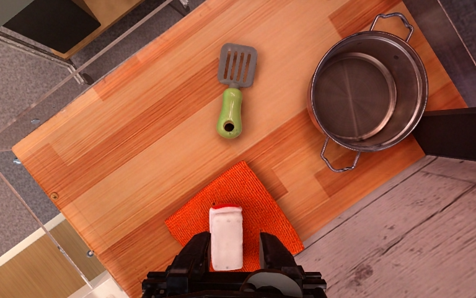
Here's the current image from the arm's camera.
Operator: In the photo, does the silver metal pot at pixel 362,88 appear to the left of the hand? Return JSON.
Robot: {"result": false}
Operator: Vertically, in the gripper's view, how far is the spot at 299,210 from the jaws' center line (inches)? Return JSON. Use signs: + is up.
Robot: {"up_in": 0.2}
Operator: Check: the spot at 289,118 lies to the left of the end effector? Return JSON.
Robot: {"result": false}
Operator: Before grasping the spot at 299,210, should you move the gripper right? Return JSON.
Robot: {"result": true}
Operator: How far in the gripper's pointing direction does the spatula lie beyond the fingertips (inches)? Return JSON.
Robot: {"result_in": 1.6}
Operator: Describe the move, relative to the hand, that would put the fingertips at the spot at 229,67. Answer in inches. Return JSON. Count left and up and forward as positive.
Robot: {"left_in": 0.2, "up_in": 5.7, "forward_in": 2.0}
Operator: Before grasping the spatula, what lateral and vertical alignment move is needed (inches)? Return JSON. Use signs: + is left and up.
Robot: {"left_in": 0.1, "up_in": 4.5}
